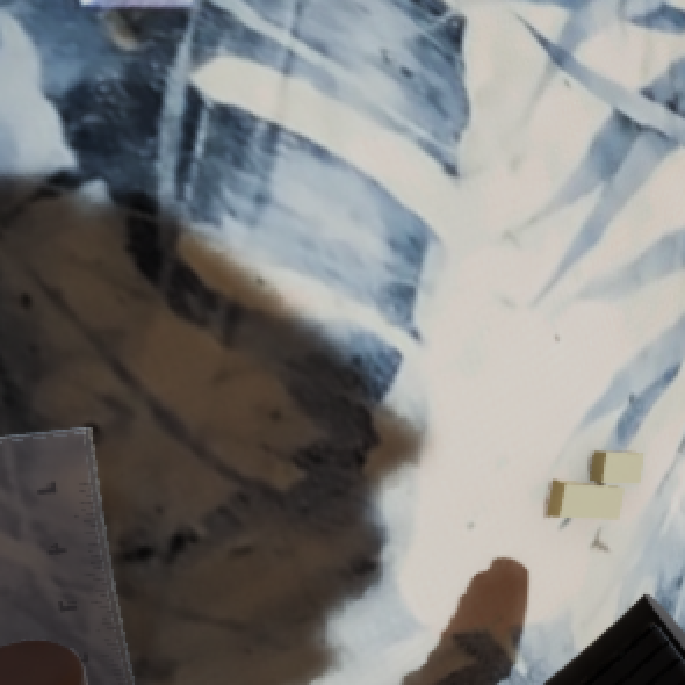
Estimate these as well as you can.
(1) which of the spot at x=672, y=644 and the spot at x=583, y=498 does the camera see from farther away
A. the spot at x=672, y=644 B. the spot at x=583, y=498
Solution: B
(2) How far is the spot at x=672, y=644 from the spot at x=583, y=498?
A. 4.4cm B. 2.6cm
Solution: A
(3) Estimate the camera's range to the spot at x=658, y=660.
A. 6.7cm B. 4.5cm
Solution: A
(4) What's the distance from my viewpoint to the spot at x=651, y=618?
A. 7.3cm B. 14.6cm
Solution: A
